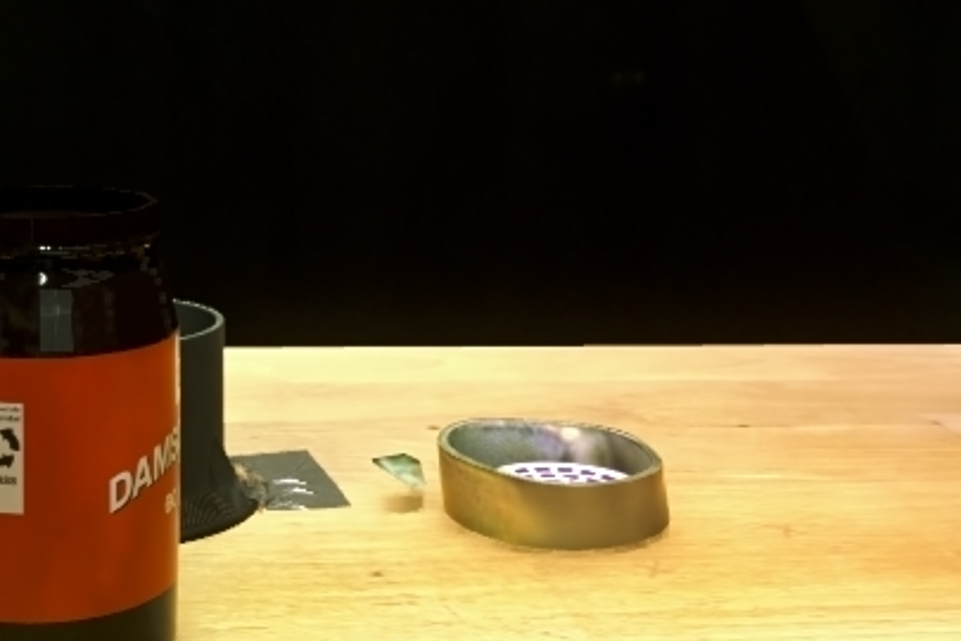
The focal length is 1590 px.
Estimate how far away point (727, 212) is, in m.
1.105
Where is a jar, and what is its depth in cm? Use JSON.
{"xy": [34, 395], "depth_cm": 39.6}
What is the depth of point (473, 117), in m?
1.077
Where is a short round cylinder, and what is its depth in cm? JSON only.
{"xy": [620, 502], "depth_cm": 53.5}
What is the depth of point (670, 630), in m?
0.471
